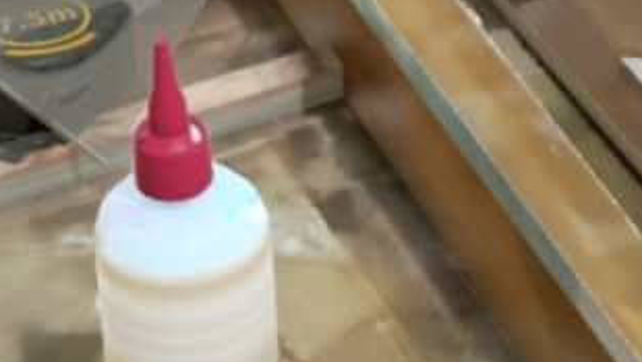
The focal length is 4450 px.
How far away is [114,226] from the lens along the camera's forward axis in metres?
1.90

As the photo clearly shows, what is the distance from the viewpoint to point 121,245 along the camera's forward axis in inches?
74.74

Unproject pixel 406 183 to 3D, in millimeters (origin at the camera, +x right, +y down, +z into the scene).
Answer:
(42, 1, 2155)

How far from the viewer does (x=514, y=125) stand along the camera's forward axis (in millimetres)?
1993

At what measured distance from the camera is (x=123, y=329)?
6.306ft

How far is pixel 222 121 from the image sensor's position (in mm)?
2193

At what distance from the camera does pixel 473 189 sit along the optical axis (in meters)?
2.06

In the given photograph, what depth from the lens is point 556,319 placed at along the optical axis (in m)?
2.00

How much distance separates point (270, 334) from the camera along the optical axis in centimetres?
194.1

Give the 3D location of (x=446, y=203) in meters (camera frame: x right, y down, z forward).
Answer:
(0.059, 0.011, 2.107)

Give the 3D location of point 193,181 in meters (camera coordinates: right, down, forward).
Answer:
(-0.054, 0.000, 1.889)

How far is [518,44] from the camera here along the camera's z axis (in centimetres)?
224.5
